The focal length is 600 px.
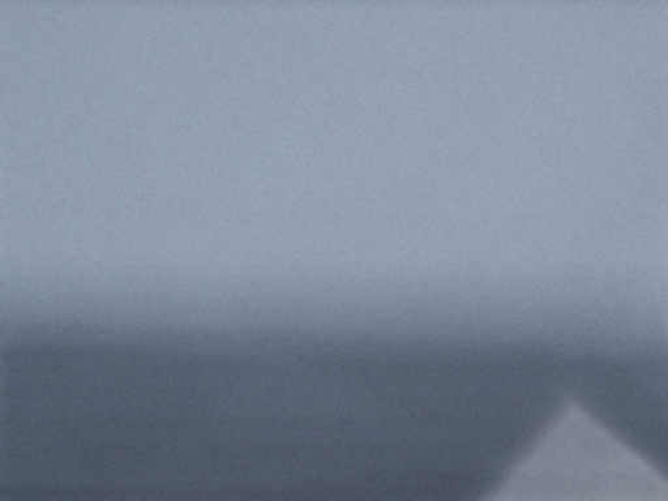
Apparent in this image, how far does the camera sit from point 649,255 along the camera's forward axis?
0.078ft

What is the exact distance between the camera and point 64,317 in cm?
2.5

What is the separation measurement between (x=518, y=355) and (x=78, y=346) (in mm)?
19

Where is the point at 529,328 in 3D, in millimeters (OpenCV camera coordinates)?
(8, 3, 26)

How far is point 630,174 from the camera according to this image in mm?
22

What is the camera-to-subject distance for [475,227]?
23mm

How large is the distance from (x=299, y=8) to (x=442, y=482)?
0.025 meters

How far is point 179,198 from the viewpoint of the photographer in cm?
2.2

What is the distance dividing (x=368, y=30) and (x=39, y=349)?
1.9cm

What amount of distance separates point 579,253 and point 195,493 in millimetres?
23

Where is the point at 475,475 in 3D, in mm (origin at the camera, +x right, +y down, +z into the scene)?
(7, 12, 31)

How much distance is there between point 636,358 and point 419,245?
0.039 feet

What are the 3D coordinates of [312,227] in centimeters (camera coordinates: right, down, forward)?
(-0.1, -0.1, 2.3)

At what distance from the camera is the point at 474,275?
24 millimetres

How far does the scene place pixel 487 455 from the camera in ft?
0.100

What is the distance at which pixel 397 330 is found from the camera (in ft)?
0.085

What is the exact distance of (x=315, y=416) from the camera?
29 mm
